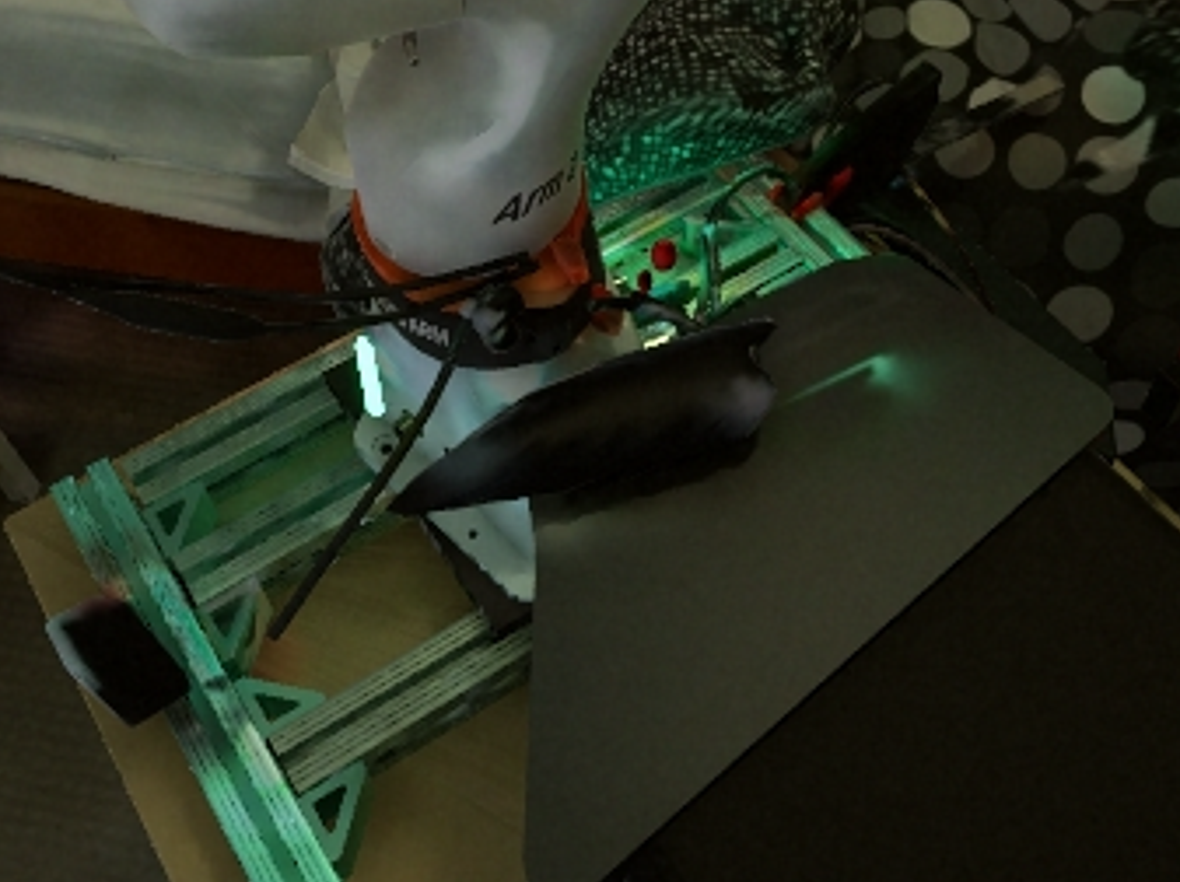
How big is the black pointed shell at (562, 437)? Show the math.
Physical size ≈ 15.9 cm
Edge pixels: (409, 481), (770, 378)
Size in pixels = √((770 - 409)² + (481 - 378)²) = 375 px
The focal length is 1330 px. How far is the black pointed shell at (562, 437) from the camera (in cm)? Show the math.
Depth = focal length × physical size / size in pixels = 1330 × 15.9 / 375 = 56.4 cm
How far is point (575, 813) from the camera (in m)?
0.49
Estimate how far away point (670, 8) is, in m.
0.83
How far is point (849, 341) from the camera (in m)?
0.60
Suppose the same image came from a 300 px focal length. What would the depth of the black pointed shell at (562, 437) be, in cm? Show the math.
Depth = focal length × physical size / size in pixels = 300 × 15.9 / 375 = 12.7 cm
